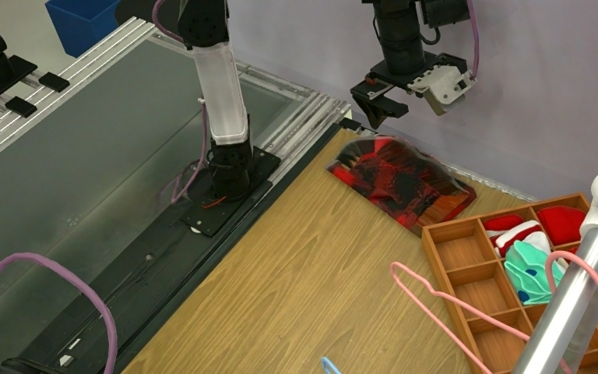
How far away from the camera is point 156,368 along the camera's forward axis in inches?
40.57

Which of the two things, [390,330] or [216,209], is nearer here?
[390,330]

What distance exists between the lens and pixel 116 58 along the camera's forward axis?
153.9cm

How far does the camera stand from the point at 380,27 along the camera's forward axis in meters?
0.978

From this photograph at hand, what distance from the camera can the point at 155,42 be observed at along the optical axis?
1565mm

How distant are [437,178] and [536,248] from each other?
0.244 meters

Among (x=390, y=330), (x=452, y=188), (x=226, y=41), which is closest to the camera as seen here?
(x=226, y=41)

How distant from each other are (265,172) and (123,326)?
362 mm

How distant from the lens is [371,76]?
1.044 metres

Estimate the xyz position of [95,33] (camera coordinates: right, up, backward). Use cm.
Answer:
(-75.8, 57.0, -263.1)

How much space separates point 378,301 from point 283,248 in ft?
0.602

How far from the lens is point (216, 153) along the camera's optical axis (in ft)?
3.665

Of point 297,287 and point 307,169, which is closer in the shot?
point 297,287

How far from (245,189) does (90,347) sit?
358mm

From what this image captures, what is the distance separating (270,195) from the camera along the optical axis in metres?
1.232

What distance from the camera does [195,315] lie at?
3.560 ft

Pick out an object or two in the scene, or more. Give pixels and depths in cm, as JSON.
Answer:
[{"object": "pink hanger", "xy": [467, 306], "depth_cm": 58.5}]

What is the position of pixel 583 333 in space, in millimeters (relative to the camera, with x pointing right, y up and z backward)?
(229, -118, -568)
